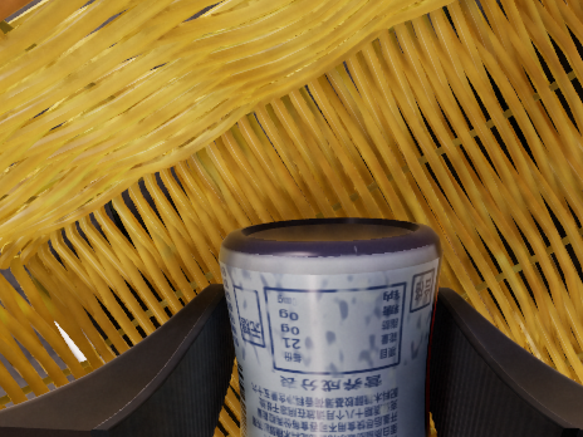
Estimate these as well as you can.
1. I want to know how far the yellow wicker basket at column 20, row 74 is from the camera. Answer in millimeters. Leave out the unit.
82
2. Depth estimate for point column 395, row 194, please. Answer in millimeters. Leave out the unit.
133
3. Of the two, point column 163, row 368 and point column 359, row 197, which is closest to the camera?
point column 163, row 368
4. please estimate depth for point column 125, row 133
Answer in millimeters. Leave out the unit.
112
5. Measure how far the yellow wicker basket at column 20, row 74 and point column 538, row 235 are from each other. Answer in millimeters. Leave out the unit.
130
